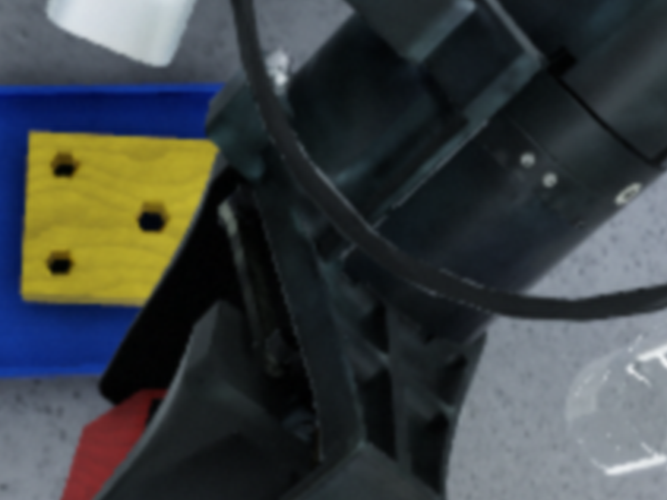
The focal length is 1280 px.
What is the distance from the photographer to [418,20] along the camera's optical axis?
0.730 ft

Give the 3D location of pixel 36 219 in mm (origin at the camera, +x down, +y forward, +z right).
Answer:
(-10, 425, -99)

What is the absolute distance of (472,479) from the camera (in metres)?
0.447

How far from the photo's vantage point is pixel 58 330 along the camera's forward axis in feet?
1.416

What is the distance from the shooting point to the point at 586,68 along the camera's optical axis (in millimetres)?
223

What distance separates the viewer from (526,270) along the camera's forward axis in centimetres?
24.5

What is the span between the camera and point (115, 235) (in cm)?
42.8

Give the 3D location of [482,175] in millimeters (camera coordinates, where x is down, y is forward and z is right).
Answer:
(-13, 231, 26)

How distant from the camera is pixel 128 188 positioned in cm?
43.3

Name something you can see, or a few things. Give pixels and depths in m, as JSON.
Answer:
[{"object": "clear beaker", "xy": [662, 400], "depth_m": 0.438}]

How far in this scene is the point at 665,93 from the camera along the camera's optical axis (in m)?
0.224
